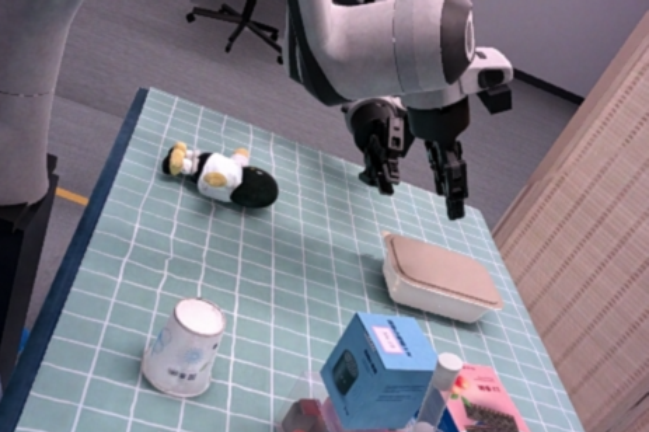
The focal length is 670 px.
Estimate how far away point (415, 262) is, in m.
0.982
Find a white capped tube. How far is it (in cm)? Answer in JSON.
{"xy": [431, 401], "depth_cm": 56.4}
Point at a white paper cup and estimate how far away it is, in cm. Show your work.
Location: (191, 340)
Edges: (162, 391), (218, 306)
Size in pixels = sqrt((218 - 162)**2 + (391 - 306)**2) = 102 px
Actual size ~ 10.2 cm
Depth = focal length * actual size / size in pixels = 670 * 10.2 / 102 = 67.0 cm
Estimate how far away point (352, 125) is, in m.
1.131
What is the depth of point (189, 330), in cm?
64.6
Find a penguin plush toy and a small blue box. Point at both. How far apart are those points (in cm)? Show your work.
Penguin plush toy: pixel (246, 187), depth ~ 98.6 cm
Small blue box: pixel (383, 363), depth ~ 58.2 cm
Difference in the image plane ~ 24.9 cm
Depth difference = 98.6 - 58.2 = 40.4 cm
Total distance = sqrt(difference in the image plane**2 + depth difference**2) = sqrt(24.9**2 + 40.4**2) = 47.5 cm
